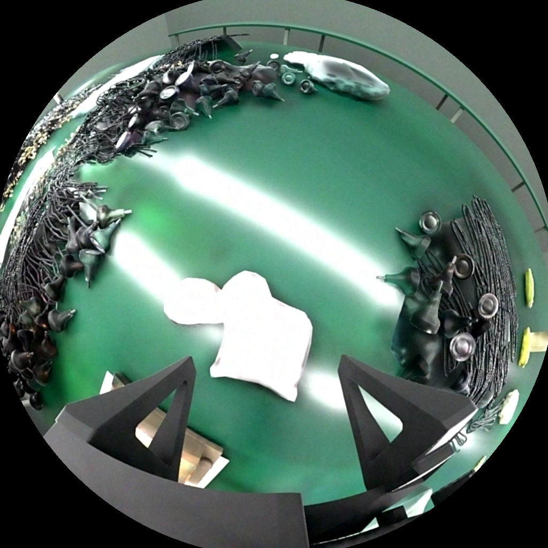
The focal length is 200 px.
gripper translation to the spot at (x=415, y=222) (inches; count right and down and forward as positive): (+7, -3, +4)
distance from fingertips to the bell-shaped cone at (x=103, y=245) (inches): 7
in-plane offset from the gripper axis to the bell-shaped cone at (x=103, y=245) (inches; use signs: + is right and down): (-6, -3)
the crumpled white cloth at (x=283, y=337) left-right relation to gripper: right
